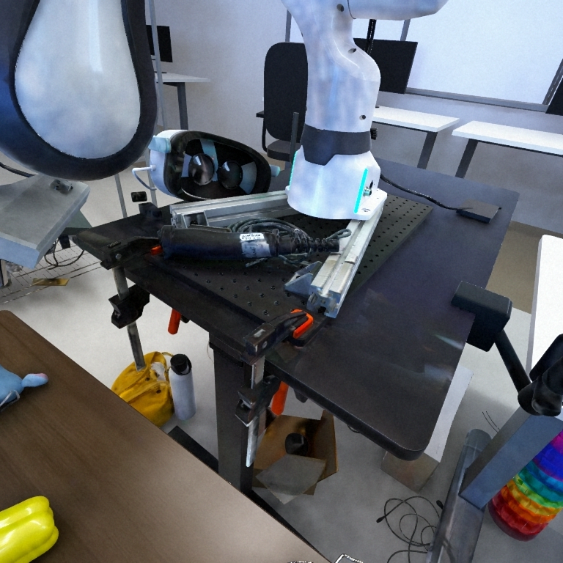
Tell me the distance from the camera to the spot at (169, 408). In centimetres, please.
108.5
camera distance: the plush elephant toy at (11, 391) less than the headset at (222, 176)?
Yes
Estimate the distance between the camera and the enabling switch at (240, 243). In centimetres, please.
46.3
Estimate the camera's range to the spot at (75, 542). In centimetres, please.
28.2
